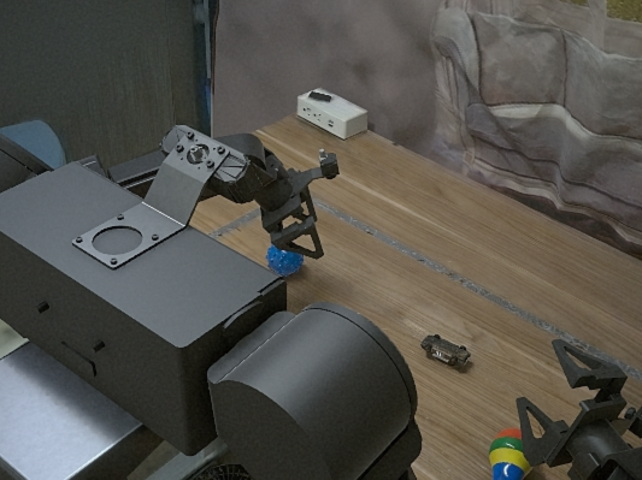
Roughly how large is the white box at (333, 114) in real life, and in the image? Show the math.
True size ≈ 15.6 cm
Edge pixels: (297, 96), (363, 129)
Size in the image = √((363 - 297)² + (129 - 96)²) = 74 px
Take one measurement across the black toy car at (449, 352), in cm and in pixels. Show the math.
True size ≈ 7.3 cm
Edge pixels: (422, 341), (467, 360)
Size in the image = √((467 - 422)² + (360 - 341)²) = 49 px
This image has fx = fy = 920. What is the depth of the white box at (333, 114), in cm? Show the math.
Depth = focal length · true size / size in the image = 920 · 15.6 / 74 = 193.9 cm
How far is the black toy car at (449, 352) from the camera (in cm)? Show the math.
Depth = focal length · true size / size in the image = 920 · 7.3 / 49 = 137.1 cm
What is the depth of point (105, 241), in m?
0.75
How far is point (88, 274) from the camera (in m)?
0.71
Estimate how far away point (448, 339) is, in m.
1.41
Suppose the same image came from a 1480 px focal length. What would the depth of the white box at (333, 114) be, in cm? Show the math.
Depth = focal length · true size / size in the image = 1480 · 15.6 / 74 = 312.0 cm
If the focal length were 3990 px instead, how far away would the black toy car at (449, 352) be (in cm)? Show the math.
Depth = focal length · true size / size in the image = 3990 · 7.3 / 49 = 594.4 cm
